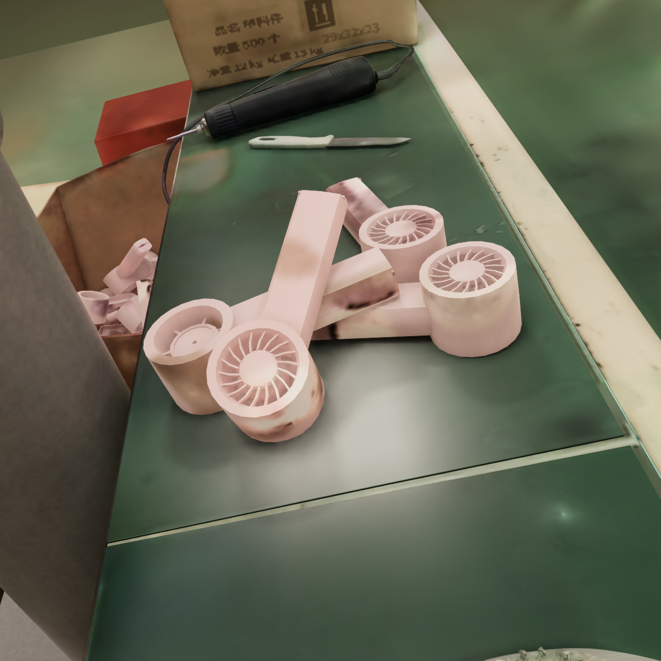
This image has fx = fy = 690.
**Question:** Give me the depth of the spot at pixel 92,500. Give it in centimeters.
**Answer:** The camera is 50.7 centimetres from the spot at pixel 92,500.

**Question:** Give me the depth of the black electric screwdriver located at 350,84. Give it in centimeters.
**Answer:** The camera is 77.6 centimetres from the black electric screwdriver located at 350,84.

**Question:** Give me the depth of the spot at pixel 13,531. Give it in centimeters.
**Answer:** The camera is 48.8 centimetres from the spot at pixel 13,531.

